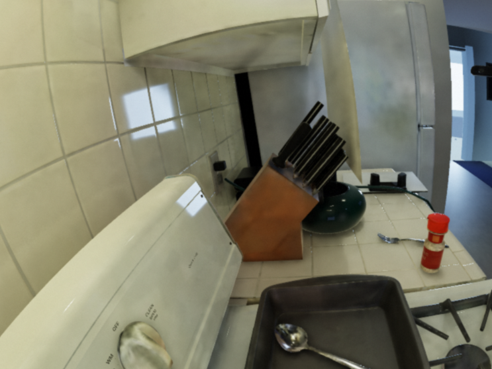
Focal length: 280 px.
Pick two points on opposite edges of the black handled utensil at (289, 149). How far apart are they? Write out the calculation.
True span ≈ 10.4 cm
Edge pixels: (275, 166), (310, 125)
Span in the image = √((310 − 275)² + (166 − 125)²) = 54 px
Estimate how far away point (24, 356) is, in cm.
10.6
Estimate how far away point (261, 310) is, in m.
0.388
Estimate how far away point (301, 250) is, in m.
0.589
